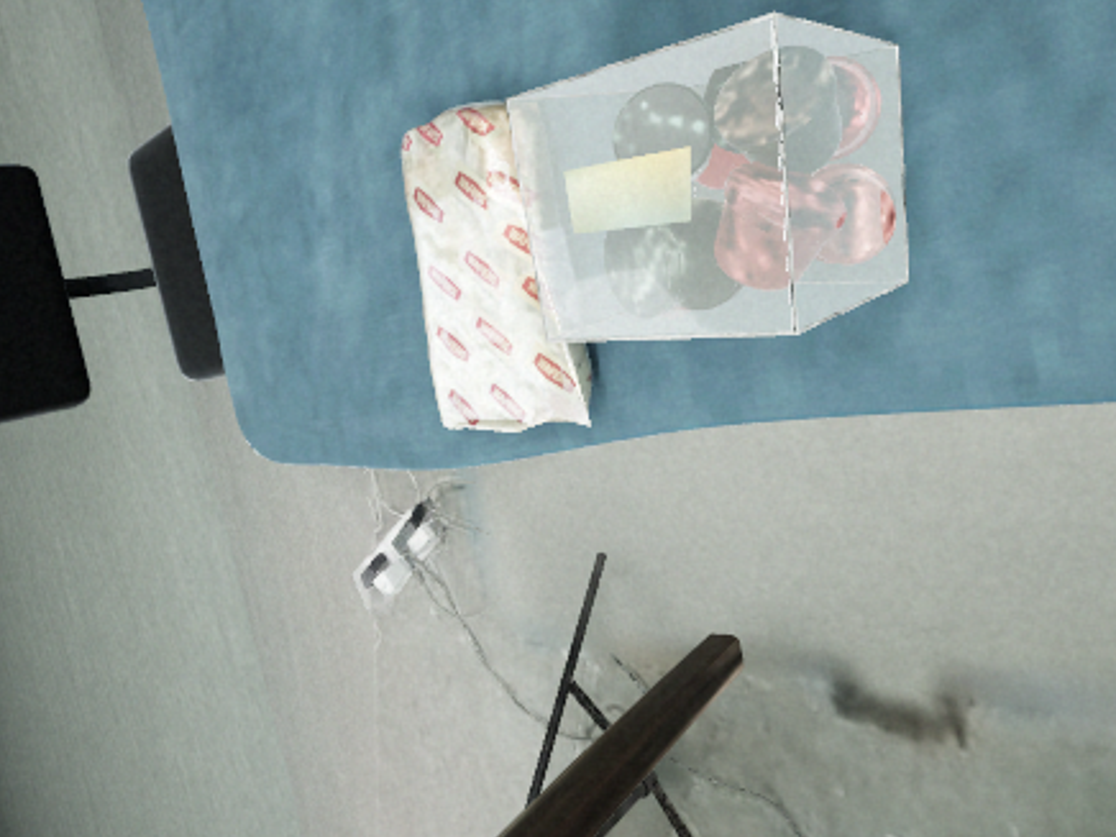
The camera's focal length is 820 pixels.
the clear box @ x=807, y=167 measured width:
75 millimeters.
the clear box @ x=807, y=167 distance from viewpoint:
208 millimeters.
